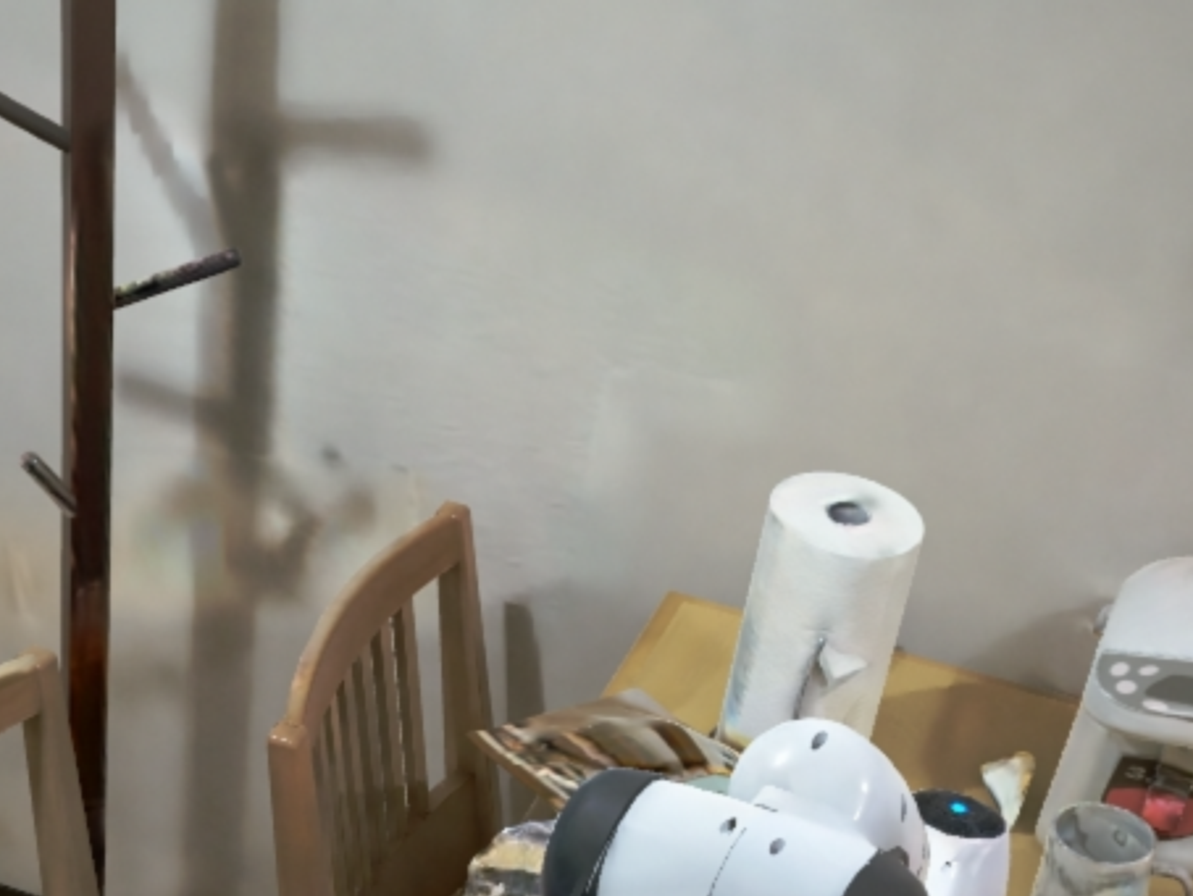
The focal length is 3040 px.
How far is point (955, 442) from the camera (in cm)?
296.8
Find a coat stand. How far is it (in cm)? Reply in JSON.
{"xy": [90, 227], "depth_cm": 285.6}
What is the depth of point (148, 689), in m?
3.499
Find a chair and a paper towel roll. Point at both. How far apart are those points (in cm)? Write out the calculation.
Chair: at (327, 792), depth: about 288.1 cm
Paper towel roll: at (834, 582), depth: about 271.7 cm
Offset in the image plane: about 50.1 cm
Depth offset = 288.1 - 271.7 = 16.4 cm
Distance = sqrt(offset in the image plane^2 + depth offset^2) = sqrt(50.1^2 + 16.4^2) = 52.7 cm
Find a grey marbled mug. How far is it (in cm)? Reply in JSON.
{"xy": [1102, 886], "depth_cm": 265.3}
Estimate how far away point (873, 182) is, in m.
2.868
